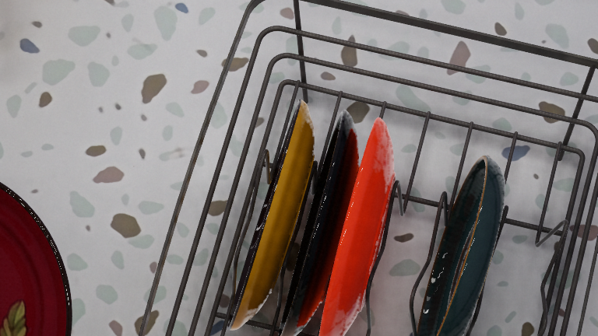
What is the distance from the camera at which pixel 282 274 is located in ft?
4.54

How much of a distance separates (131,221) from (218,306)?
96 mm

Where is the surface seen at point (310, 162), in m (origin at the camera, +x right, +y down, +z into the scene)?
(0.007, -0.004, 1.379)

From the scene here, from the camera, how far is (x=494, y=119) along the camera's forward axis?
151.8 centimetres

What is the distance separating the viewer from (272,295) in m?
1.47

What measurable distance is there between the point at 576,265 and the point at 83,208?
33.5cm

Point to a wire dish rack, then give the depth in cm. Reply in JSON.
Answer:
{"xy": [443, 204], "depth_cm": 142.4}

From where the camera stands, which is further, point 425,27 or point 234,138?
point 234,138

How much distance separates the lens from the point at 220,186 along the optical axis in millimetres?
1504

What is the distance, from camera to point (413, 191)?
149.9cm

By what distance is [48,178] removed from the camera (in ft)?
4.95

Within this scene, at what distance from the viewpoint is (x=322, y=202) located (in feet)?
4.38

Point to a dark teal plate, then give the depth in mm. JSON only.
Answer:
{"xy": [462, 249], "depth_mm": 1443}

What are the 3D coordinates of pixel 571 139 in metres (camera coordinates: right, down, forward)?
(0.183, -0.019, 1.511)

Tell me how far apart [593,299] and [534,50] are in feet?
0.57

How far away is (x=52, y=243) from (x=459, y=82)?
41.8 cm

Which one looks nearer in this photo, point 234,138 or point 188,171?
point 188,171

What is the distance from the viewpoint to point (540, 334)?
1365 millimetres

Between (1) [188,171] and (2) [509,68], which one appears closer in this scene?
(1) [188,171]
